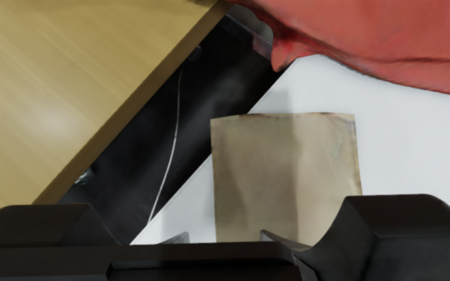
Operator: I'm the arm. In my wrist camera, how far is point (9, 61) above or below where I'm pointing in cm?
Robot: up by 8.5 cm
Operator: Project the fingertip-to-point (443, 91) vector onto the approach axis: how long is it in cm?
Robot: 8.0 cm
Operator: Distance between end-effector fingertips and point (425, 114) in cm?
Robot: 18.4 cm
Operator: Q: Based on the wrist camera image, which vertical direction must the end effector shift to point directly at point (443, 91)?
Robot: up
